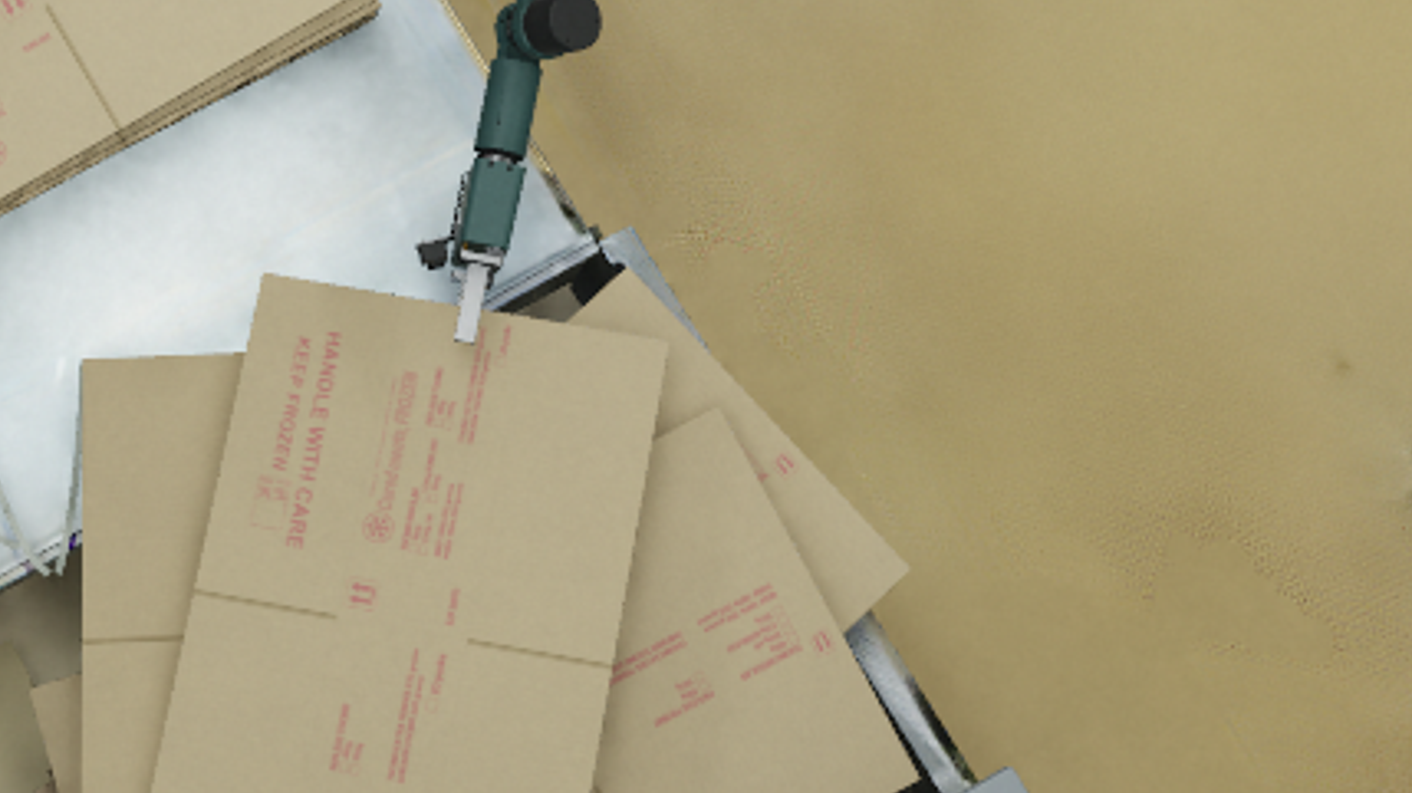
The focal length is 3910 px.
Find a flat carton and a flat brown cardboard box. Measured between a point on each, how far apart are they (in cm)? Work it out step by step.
Flat carton: pixel (139, 491), depth: about 341.4 cm
Flat brown cardboard box: pixel (508, 485), depth: about 339.2 cm
Difference across the image: about 32.2 cm
Depth difference = 341.4 - 339.2 = 2.2 cm
Distance = sqrt(difference across the image^2 + depth difference^2) = sqrt(32.2^2 + 2.2^2) = 32.3 cm
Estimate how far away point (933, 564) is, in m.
4.239
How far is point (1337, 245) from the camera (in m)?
4.350
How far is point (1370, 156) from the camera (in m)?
4.374
